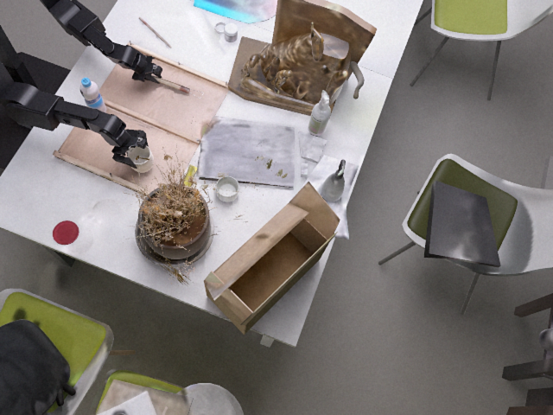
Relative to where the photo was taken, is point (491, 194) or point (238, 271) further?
point (491, 194)

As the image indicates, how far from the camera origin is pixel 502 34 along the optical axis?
8.774 ft

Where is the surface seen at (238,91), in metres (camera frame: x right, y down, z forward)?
(-0.153, -0.463, 2.083)

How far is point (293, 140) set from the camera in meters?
2.03

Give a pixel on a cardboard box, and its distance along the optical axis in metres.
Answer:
[292, 237], 1.893 metres

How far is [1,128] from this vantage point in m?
2.50

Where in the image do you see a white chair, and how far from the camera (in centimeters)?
(459,18), 271.4 centimeters

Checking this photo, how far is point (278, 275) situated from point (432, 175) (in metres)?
0.96

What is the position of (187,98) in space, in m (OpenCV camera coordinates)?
(-0.352, -0.434, 2.078)

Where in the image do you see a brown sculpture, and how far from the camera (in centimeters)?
(303,54), 194.0 centimeters

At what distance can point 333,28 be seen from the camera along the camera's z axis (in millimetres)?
1912

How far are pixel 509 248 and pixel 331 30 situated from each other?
1.19 m

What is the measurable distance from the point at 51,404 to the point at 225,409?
0.61 meters

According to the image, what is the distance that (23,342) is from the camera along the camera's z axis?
1857 millimetres

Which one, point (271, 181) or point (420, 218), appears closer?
point (271, 181)

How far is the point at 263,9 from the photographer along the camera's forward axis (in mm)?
2268

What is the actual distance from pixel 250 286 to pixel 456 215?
0.97 metres

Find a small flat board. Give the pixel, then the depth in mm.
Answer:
(174, 402), 1895 mm

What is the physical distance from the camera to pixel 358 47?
193.6 cm

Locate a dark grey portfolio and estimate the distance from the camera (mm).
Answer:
(448, 214), 2216 mm

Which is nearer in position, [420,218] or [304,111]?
[304,111]

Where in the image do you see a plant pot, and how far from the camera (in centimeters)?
[174,233], 162.8 centimeters

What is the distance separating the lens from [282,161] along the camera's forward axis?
1997mm
